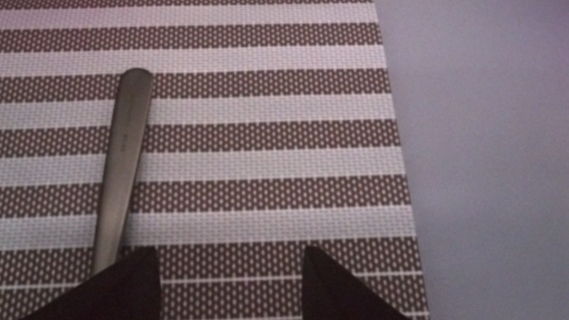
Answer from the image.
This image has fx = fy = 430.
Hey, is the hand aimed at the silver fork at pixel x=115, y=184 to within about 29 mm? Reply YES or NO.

NO.

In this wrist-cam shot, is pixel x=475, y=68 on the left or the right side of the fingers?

Right, that's it.

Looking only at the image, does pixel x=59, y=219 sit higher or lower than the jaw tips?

Pixel x=59, y=219 is higher in the image.

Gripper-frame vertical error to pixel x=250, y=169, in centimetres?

The TCP, moving up or down in the end effector's frame to center on pixel x=250, y=169, needs to go 1.1 cm down.

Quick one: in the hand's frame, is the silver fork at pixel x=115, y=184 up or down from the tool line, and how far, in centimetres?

Go 1.2 cm down.

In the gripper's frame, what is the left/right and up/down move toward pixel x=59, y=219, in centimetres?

It's 6.2 cm to the left and 2.2 cm down in the gripper's frame.

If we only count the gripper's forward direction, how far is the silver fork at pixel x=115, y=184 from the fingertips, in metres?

About 0.060 m, forward only.

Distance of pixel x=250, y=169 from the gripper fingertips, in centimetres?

Estimated at 7.0 cm.

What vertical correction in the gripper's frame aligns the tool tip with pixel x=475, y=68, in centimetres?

The gripper's vertical error to pixel x=475, y=68, expressed in its own frame, is 1.8 cm up.

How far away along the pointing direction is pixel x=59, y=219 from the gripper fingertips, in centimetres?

Something like 5.5 cm.

